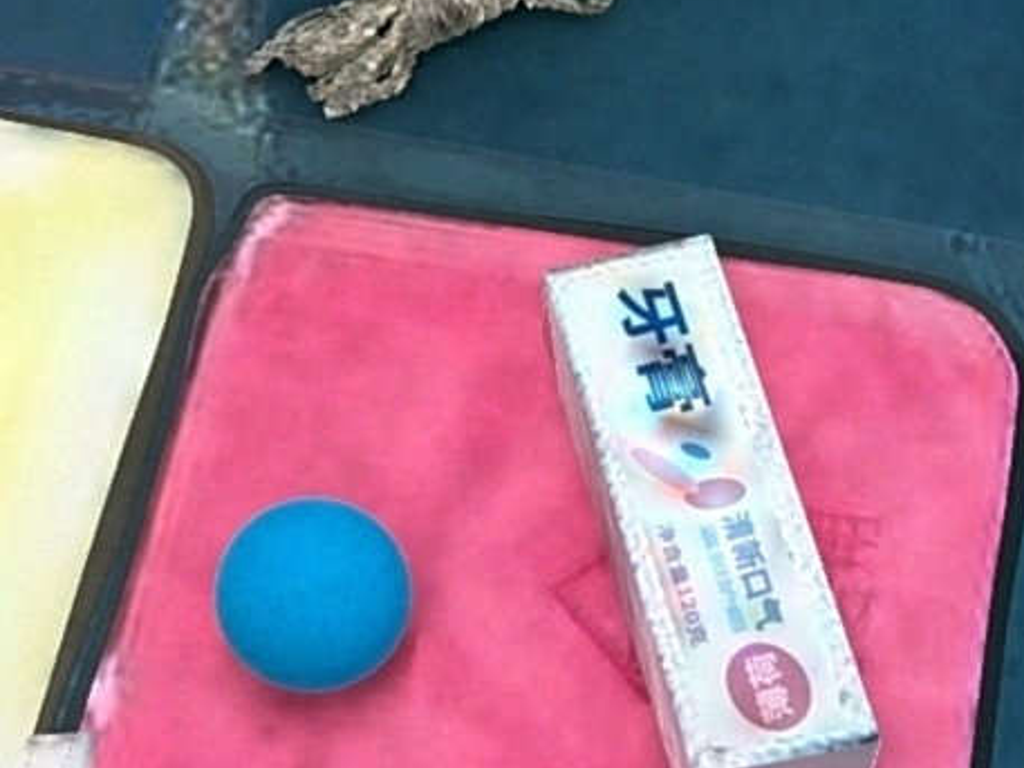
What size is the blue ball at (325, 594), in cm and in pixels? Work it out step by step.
Real span ≈ 6.1 cm
Edges: (215, 594), (411, 594)
Span in the image = 411 - 215 = 196 px
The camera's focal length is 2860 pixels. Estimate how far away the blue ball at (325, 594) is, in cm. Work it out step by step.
Depth = focal length · real span / span in the image = 2860 · 6.1 / 196 = 89.0 cm
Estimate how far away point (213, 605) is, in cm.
94.1
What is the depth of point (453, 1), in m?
1.043
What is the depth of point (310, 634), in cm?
88.2
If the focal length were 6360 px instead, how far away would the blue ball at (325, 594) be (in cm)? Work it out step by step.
Depth = focal length · real span / span in the image = 6360 · 6.1 / 196 = 197.9 cm
